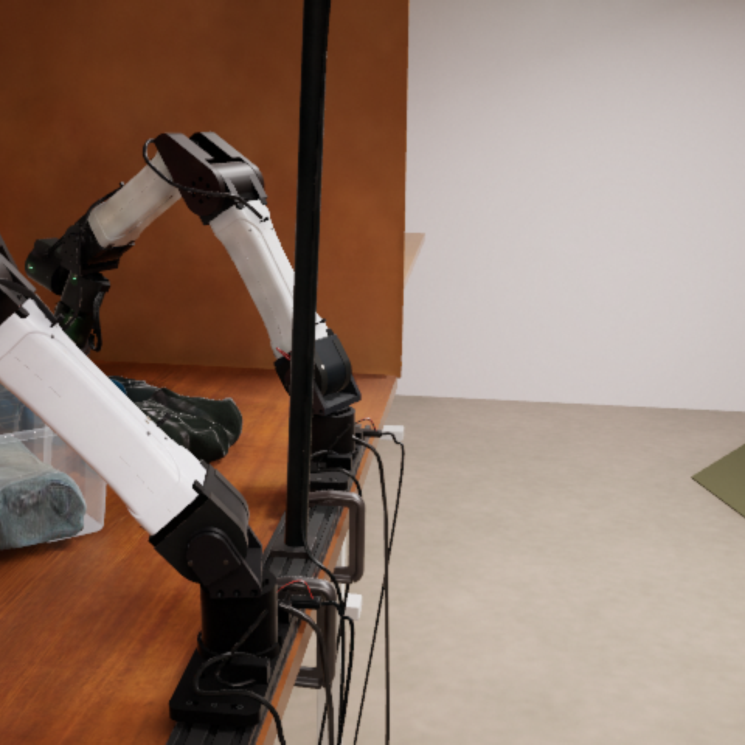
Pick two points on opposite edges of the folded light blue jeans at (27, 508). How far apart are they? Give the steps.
Physical size: about 7.0 cm
Endpoints: (22, 481), (35, 544)
Apparent size = sqrt((35 - 22)^2 + (544 - 481)^2) = 64 px
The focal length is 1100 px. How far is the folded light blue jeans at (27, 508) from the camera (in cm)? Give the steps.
Depth = focal length * physical size / apparent size = 1100 * 7.0 / 64 = 120.3 cm
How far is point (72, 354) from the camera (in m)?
0.829
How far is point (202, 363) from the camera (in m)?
1.983
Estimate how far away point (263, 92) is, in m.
1.825
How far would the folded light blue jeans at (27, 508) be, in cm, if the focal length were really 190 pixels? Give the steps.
Depth = focal length * physical size / apparent size = 190 * 7.0 / 64 = 20.8 cm
